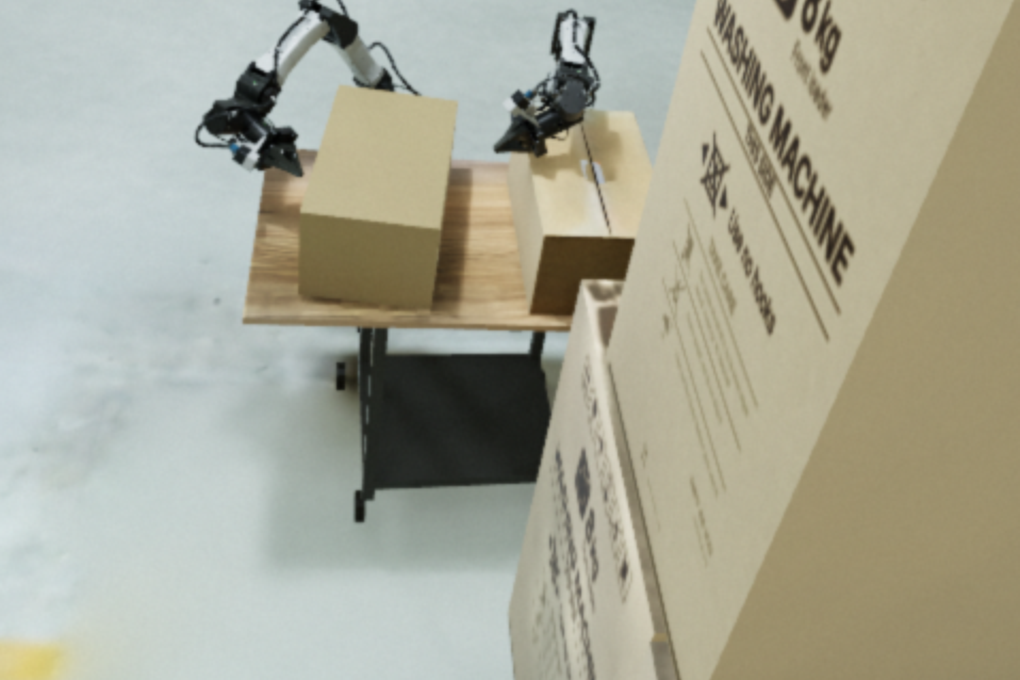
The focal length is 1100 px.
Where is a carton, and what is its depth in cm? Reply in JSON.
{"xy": [350, 231], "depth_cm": 220.4}
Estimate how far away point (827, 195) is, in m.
0.97
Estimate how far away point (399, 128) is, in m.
2.46
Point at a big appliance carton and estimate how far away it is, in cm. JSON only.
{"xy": [961, 56], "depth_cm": 77.1}
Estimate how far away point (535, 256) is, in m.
2.33
